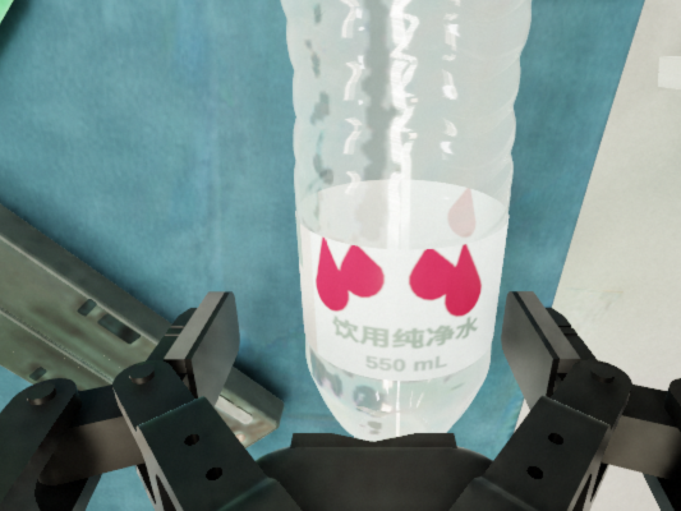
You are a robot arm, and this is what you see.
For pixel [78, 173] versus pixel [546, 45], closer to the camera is pixel [546, 45].
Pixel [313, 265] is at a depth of 12.9 cm.
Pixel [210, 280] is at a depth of 19.5 cm.
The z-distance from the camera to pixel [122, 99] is 16.6 cm.
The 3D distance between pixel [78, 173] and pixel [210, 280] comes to 6.3 cm.
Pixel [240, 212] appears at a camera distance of 18.1 cm.
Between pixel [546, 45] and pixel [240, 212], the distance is 12.4 cm.
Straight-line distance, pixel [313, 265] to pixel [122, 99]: 9.8 cm.
